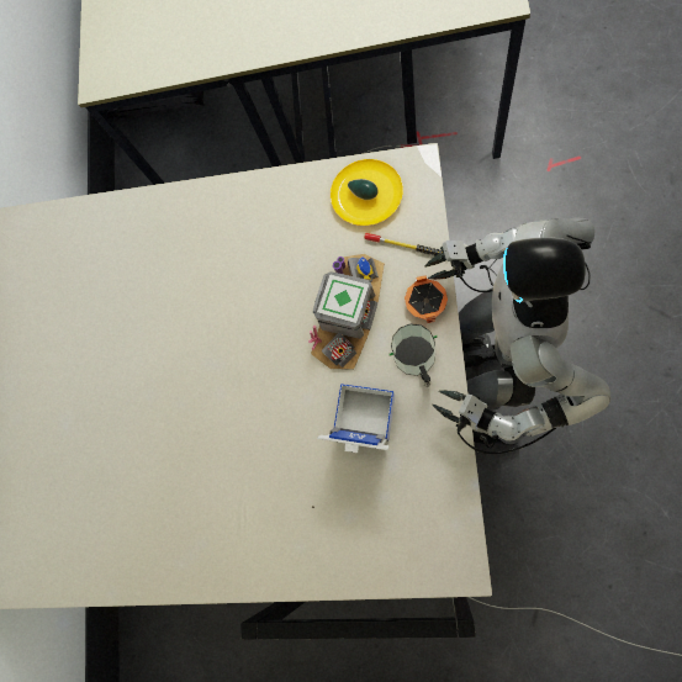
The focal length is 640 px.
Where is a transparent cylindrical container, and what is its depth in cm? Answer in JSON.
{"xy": [407, 345], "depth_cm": 164.0}
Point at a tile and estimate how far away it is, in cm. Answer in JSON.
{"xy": [345, 304], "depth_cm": 159.6}
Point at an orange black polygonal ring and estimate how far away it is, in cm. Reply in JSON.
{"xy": [439, 305], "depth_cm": 163.1}
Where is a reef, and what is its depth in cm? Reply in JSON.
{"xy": [322, 337], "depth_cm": 169.3}
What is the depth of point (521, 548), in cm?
218.7
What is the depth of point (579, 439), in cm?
224.1
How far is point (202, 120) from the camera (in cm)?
292.3
